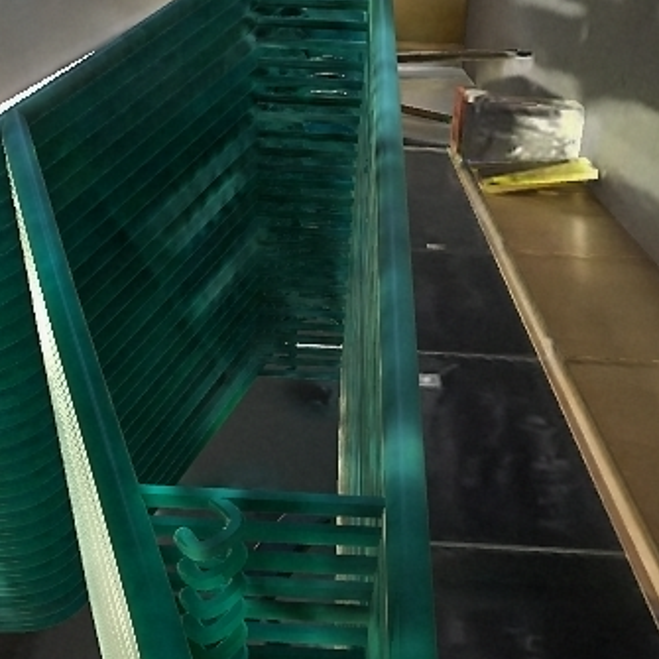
Input: Please tell me the depth of the surface at x=416, y=616 as seen from the camera. [millimeters]
Output: ~170 millimeters
Input: What's the depth of the surface at x=12, y=457 in this frame, in millimeters?
Output: ~367 millimeters
Input: I need the actual distance from the surface at x=266, y=50 to the surface at x=317, y=504, not the on-screen one. [millimeters]
Output: ~307 millimeters
Input: I'm trying to tell which is farther from the camera, the surface at x=221, y=303 or the surface at x=109, y=539.
Output: the surface at x=221, y=303
Input: Find the distance between the surface at x=317, y=504 and the camera. [millimeters]
Output: ~191 millimeters
Input: is the camera less than 200 millimeters away from the surface at x=4, y=256
Answer yes or no.
Output: no
